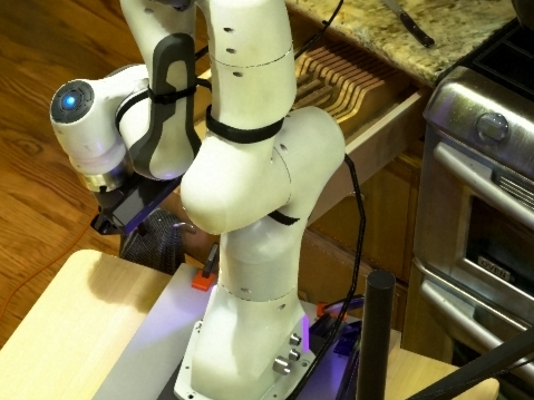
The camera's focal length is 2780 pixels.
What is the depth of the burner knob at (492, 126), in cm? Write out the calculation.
True size ≈ 5.0 cm
Edges: (492, 112), (492, 145)
Apparent size = 145 - 112 = 33 px
Depth = focal length · true size / apparent size = 2780 · 5.0 / 33 = 421.2 cm
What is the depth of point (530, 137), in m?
4.174
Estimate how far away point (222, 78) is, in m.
3.641
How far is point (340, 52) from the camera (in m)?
4.508
